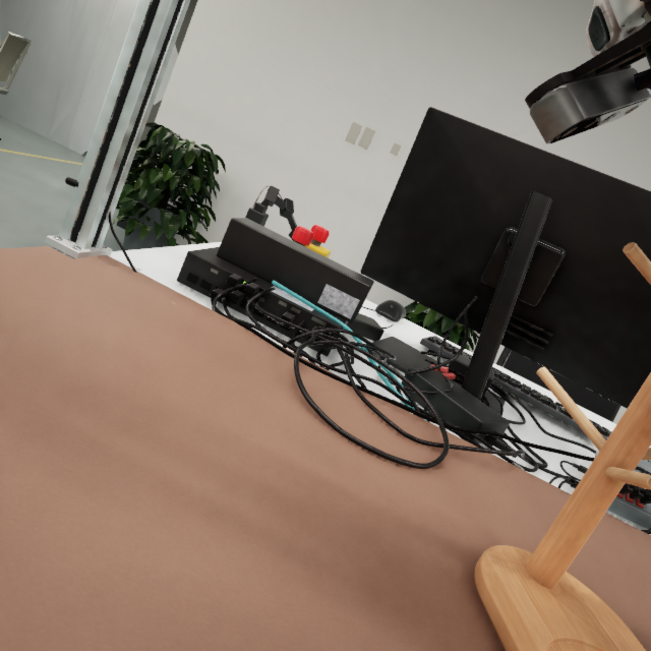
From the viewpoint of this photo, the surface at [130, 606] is 26.0 centimeters away.
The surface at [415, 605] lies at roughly 35.3 centimeters from the camera.
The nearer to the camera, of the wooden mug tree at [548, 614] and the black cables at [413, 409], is the wooden mug tree.
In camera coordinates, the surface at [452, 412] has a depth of 73.8 centimeters.
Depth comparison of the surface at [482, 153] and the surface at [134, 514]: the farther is the surface at [482, 153].
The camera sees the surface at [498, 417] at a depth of 76.0 centimeters.
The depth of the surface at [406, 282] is 100.5 centimeters.
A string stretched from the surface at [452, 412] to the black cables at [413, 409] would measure 6.3 centimeters.
